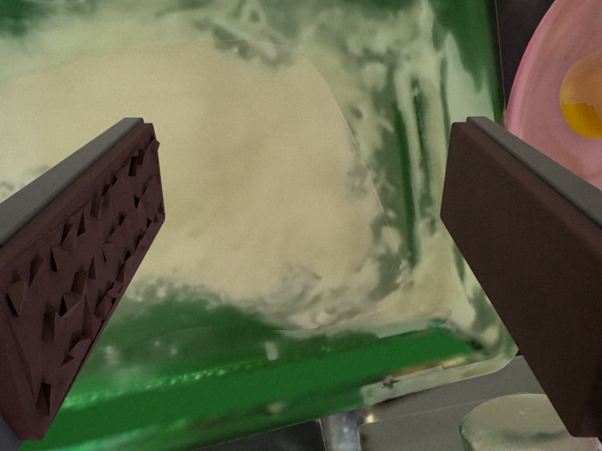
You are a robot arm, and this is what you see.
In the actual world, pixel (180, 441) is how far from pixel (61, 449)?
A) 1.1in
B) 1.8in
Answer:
B
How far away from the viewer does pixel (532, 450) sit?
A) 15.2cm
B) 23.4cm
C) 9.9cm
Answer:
A
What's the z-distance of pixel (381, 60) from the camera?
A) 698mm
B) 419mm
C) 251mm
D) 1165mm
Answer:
C
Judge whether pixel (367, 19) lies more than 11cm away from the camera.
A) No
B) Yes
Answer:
B
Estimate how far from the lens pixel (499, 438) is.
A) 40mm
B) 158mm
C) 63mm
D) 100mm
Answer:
B
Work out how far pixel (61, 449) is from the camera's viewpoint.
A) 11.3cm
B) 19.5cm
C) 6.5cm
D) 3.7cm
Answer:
B
